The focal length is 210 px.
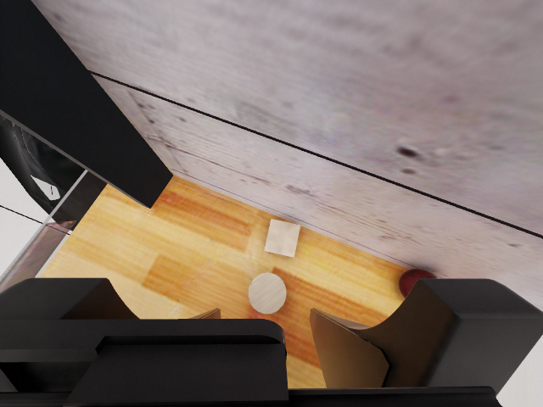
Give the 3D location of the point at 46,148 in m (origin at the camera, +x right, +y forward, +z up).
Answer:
(-0.667, 0.609, 0.162)

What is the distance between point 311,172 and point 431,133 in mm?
58

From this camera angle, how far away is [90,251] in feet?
0.659

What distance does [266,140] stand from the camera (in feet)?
0.351

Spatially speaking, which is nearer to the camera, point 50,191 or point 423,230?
point 423,230

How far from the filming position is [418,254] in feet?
0.524

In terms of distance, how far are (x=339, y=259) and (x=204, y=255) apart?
0.133 m

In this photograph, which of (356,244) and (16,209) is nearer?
(356,244)

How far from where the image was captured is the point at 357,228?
0.162 metres

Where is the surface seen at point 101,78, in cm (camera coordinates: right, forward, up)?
(-9.7, 11.7, 7.1)

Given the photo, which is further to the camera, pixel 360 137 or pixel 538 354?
pixel 538 354

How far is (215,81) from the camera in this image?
0.085 metres

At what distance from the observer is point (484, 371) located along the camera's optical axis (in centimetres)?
4.6

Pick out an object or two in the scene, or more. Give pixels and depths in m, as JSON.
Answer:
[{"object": "beige block", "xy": [279, 240], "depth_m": 0.196}, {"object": "beige wooden cylinder", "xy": [264, 298], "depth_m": 0.163}]

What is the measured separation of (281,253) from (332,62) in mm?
161

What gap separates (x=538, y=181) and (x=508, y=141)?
0.023 metres

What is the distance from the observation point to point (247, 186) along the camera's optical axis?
17.6 centimetres

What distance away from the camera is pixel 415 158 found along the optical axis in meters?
0.079
